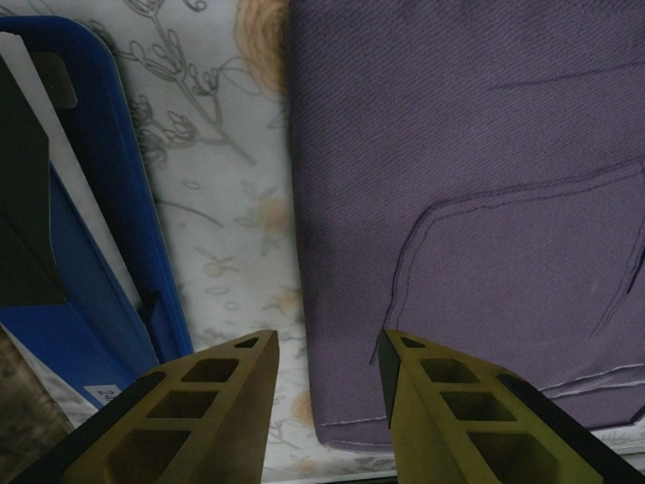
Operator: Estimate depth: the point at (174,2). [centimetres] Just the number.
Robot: 9.0
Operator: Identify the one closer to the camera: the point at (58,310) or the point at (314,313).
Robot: point at (58,310)
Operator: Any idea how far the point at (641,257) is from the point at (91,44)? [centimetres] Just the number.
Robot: 24.4
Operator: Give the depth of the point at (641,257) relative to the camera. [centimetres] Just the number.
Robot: 13.3
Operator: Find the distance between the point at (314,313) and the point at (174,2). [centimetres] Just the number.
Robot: 13.3
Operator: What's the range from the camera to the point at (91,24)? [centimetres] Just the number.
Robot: 9.2
